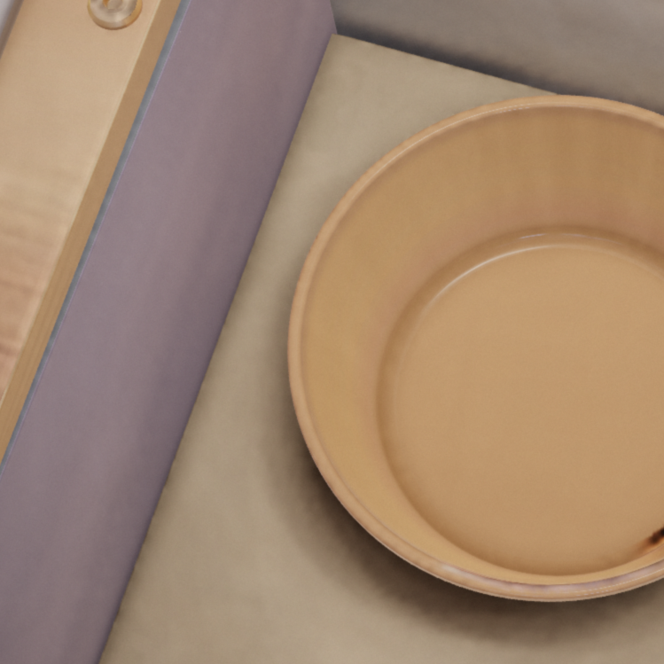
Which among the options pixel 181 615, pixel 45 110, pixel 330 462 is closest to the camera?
pixel 45 110

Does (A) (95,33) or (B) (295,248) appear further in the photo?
(B) (295,248)

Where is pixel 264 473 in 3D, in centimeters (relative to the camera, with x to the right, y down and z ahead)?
(-1.1, 2.3, 50.5)

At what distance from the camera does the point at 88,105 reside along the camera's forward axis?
42.5cm

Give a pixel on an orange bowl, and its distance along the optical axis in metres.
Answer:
[597, 298], 0.505 metres

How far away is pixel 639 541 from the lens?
19.34 inches

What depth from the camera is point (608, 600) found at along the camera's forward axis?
493 millimetres

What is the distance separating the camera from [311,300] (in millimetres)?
479

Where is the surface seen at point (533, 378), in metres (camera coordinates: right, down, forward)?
(0.033, 0.008, 0.502)

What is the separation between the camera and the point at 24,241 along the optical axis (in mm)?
419

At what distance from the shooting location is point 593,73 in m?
0.515

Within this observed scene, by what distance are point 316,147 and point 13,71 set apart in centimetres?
10.3

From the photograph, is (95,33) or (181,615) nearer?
(95,33)

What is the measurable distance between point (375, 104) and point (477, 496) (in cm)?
7.3

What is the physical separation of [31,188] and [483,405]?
0.108 metres

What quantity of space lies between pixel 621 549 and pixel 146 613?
0.254 ft

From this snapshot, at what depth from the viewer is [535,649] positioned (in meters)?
0.491

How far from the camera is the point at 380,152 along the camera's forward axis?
1.710 feet
